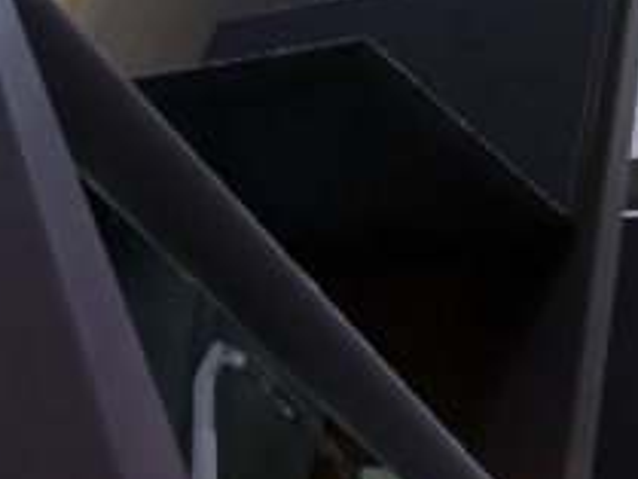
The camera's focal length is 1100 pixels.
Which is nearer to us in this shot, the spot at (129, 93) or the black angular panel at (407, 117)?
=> the spot at (129, 93)
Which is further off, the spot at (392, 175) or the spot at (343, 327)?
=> the spot at (392, 175)
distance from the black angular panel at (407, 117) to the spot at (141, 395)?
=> 39.3 cm
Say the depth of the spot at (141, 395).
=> 15.5 cm
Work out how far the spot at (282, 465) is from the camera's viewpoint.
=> 63.3 cm
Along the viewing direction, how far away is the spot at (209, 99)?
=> 54.1 cm
